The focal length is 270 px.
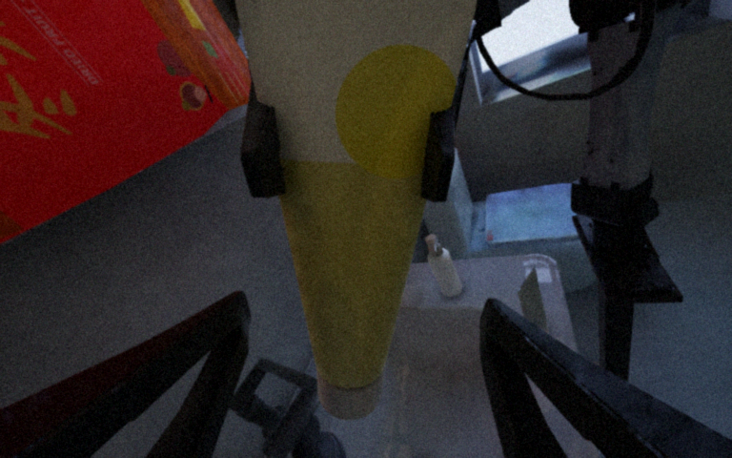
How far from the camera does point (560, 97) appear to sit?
195 millimetres

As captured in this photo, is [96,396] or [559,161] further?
[559,161]

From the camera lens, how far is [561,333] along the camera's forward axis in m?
0.417

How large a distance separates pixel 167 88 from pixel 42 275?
0.239 metres

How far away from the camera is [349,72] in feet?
0.244

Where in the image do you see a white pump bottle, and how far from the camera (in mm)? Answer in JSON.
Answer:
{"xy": [438, 268], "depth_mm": 512}

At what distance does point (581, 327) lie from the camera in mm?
1057

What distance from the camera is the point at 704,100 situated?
1050 mm

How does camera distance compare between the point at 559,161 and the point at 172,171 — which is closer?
the point at 172,171

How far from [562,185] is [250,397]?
1375 millimetres

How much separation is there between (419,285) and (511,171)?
115.9 centimetres

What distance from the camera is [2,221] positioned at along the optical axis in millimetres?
209

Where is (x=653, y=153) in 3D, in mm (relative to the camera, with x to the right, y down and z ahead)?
(1273, -336, 1209)

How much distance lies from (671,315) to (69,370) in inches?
61.39

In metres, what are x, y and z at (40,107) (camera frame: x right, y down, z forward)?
(-0.264, -0.099, 0.222)

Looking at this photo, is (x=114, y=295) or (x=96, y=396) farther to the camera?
(x=114, y=295)

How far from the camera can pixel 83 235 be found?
0.319 meters

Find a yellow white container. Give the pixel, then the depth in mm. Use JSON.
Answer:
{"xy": [358, 134], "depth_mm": 78}

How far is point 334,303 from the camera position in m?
0.095

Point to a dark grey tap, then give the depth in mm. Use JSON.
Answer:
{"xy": [300, 427], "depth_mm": 252}
